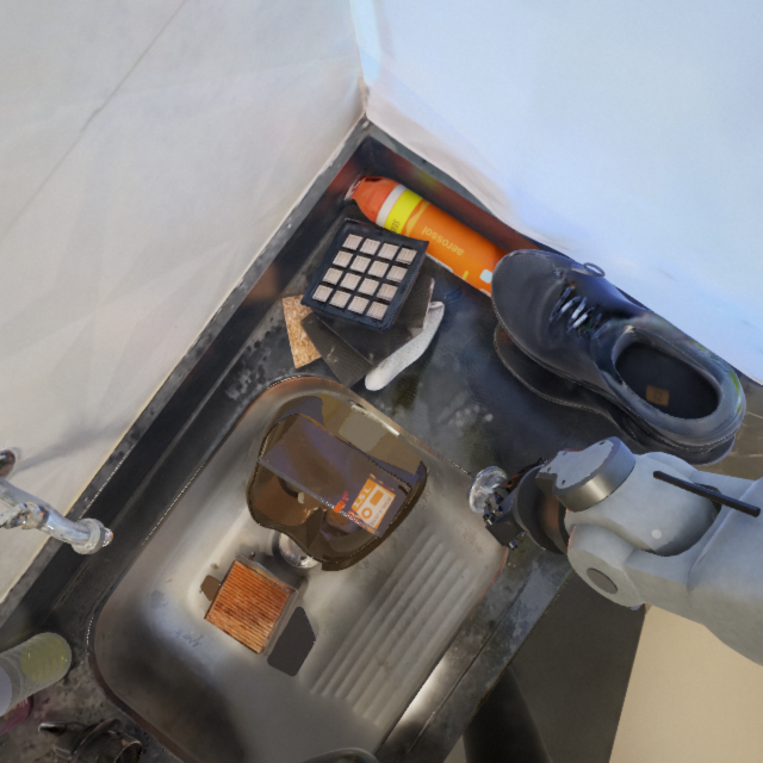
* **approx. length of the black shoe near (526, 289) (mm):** 283
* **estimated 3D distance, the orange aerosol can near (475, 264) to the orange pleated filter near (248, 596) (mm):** 596
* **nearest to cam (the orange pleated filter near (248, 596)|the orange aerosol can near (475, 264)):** orange aerosol can
